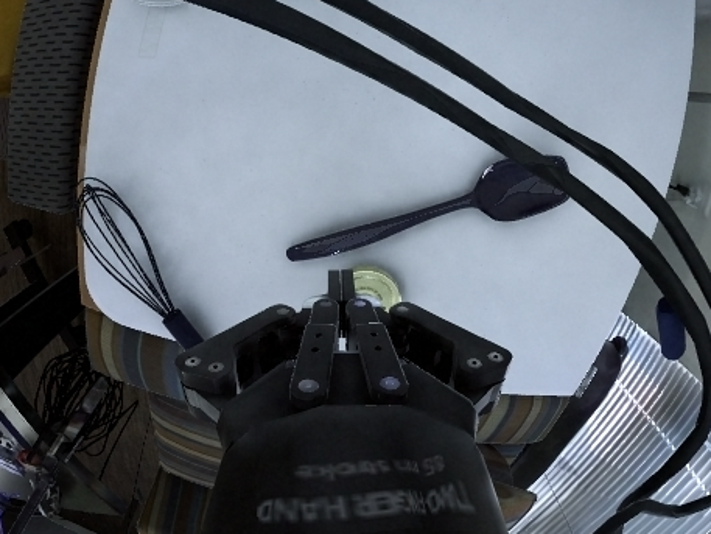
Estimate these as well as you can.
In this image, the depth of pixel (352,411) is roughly seven centimetres.
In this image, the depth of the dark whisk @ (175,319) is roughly twenty-nine centimetres.
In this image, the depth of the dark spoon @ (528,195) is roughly twenty-nine centimetres.
